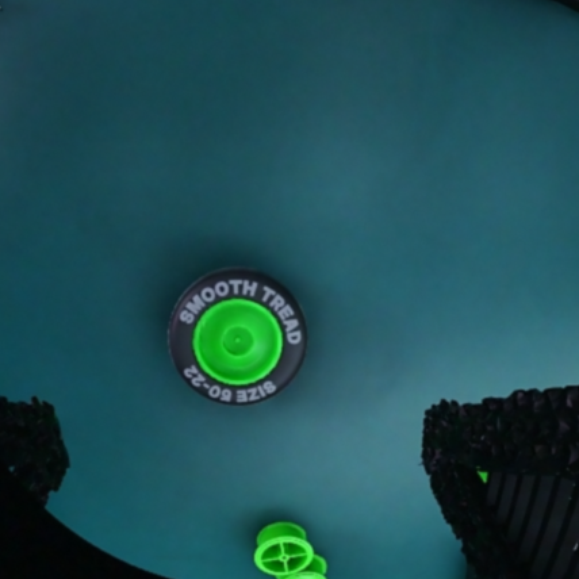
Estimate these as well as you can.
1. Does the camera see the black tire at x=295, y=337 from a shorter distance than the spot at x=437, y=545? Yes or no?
yes
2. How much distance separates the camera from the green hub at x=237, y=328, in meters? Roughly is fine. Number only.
0.14
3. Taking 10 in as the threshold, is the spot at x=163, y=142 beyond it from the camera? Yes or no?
no
